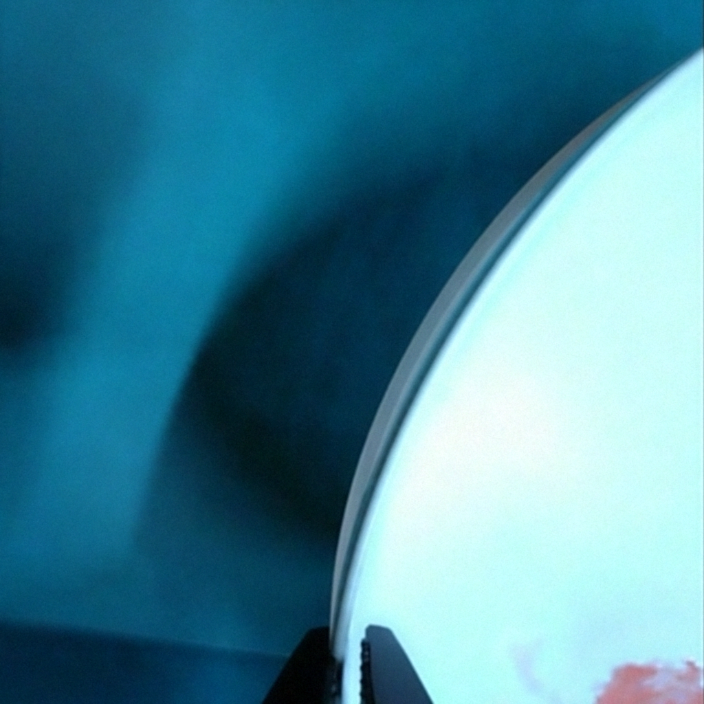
How much distance separates the camera from point (25, 353), in centimetres? Round it.
12
Estimate the true distance between point (698, 83) and point (548, 245). Use centimetres. Round it.
3
does point (138, 117) exceed 20 centimetres in distance from the camera
Answer yes or no.
No
What's the camera depth reading for point (548, 245), in centimetres? Round it.
9
